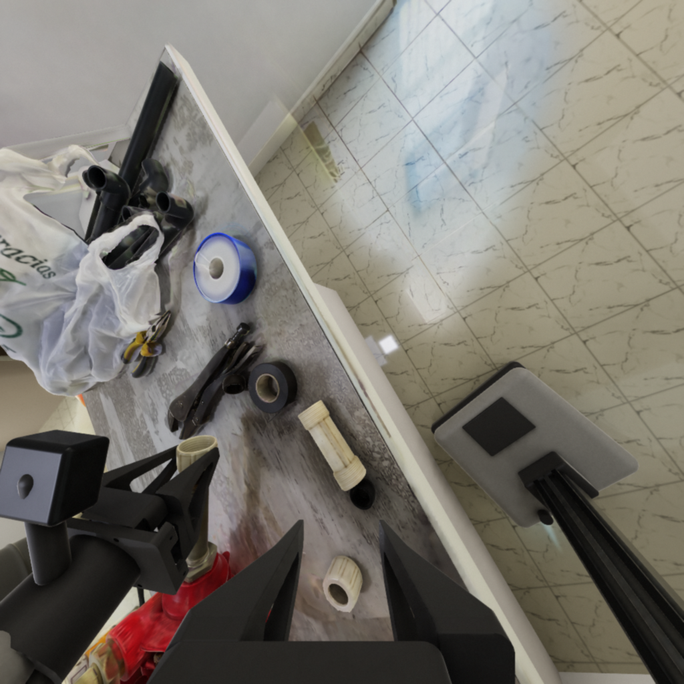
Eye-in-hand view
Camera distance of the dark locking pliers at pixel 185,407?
Around 0.334 metres
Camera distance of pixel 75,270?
Around 0.354 metres
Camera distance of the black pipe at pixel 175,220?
Around 0.310 metres
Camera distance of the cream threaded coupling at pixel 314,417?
Around 0.231 metres
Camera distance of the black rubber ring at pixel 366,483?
Around 0.233 metres
